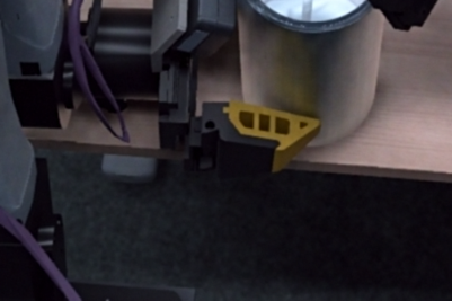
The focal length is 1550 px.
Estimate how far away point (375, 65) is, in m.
0.94
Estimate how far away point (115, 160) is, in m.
1.64
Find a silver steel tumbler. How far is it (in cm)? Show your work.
Position in the image: (335, 60)
Edges: (240, 60), (376, 82)
Apparent span = sqrt((376 - 240)^2 + (82 - 60)^2) = 138 px
Real span: about 8.6 cm
Depth = focal length * real span / apparent span = 1550 * 8.6 / 138 = 96.6 cm
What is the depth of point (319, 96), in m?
0.92
